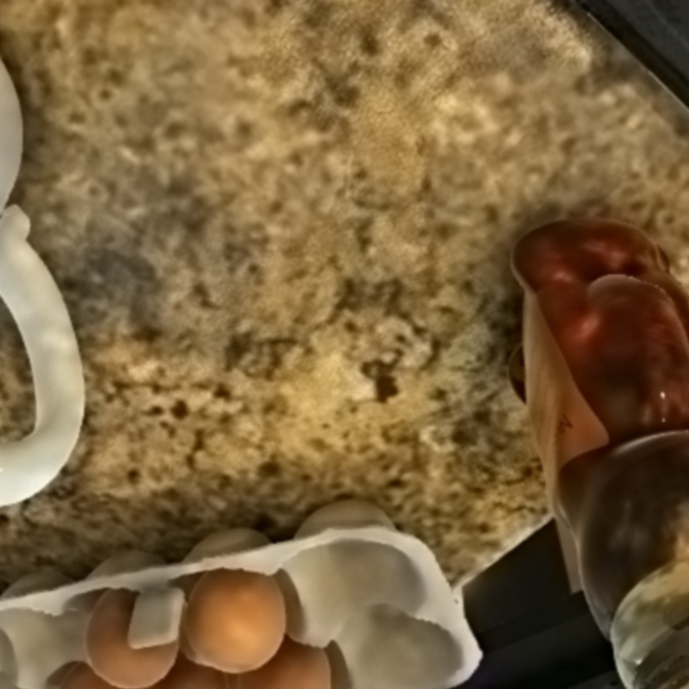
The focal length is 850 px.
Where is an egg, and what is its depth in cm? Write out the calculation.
Pixel: (240, 637)
Edges: (185, 619), (285, 619)
Apparent size = 285 − 185 = 100 px
True size ≈ 3.5 cm
Distance = focal length × true size / apparent size = 850 × 3.5 / 100 = 29.8 cm
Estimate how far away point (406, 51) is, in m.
0.217
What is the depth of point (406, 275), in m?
0.253
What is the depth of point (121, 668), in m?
0.282
